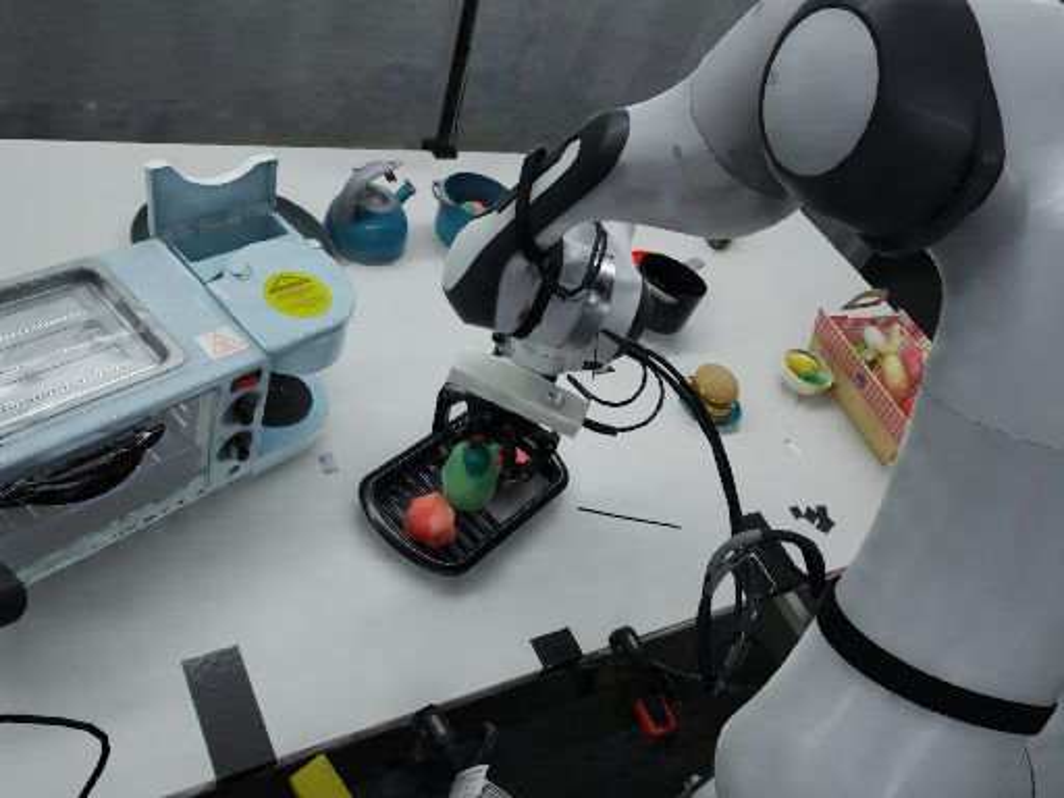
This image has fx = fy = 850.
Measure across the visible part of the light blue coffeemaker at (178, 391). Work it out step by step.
Physical size ≈ 40.9 cm
Opposite edges: (113, 542), (278, 165)
Apparent size = √((278 − 113)² + (542 − 165)²) = 412 px
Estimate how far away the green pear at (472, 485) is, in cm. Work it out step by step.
Physical size ≈ 7.7 cm
Opposite edges: (457, 445), (481, 509)
Apparent size = √((481 − 457)² + (509 − 445)²) = 68 px
Distance = focal length × physical size / apparent size = 850 × 7.7 / 68 = 96.2 cm
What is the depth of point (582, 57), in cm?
183.4
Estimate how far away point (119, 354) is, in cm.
72.4
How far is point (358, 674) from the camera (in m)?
0.81
